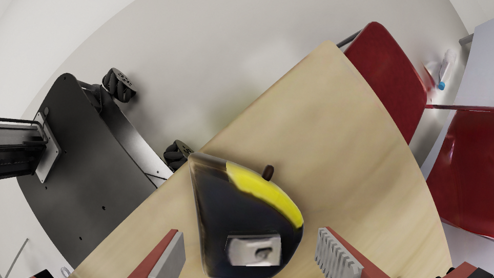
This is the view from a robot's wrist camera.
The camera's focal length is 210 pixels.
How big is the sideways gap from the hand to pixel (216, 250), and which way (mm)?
19 mm to the left, approximately.

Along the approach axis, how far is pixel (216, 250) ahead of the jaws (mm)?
Roughly 9 mm ahead of the tips.

